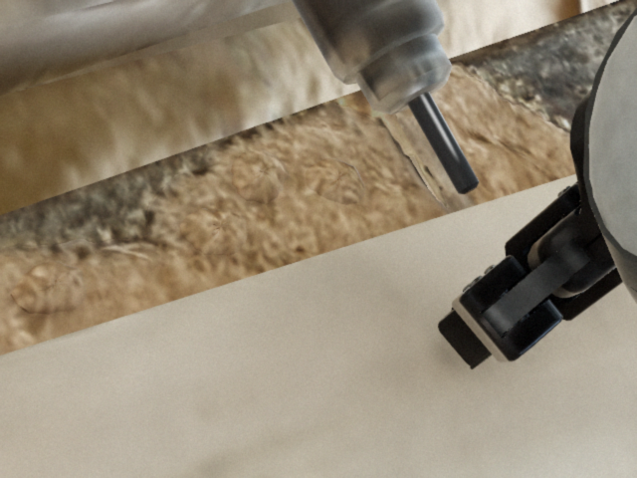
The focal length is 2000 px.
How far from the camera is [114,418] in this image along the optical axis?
0.67 m

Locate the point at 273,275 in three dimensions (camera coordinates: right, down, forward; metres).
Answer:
(-0.017, 0.013, 0.729)

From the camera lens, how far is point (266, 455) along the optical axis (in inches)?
27.30

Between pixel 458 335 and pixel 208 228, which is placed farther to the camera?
pixel 208 228

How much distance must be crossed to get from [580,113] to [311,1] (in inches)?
8.92

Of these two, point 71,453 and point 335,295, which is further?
point 335,295

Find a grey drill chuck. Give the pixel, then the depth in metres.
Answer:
[377,48], 0.821 metres

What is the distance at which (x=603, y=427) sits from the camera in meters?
0.77

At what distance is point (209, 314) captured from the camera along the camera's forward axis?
2.325ft

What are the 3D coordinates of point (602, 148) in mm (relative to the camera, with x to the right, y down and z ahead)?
(63, -20, 443)

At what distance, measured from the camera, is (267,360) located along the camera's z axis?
711 mm

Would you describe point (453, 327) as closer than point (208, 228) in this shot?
Yes

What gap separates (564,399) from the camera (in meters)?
0.77

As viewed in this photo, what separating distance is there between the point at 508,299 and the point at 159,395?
0.426ft

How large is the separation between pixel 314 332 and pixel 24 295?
10.8cm

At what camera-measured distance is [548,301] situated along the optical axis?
640 mm

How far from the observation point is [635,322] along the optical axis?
0.80 m

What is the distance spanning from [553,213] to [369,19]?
192mm
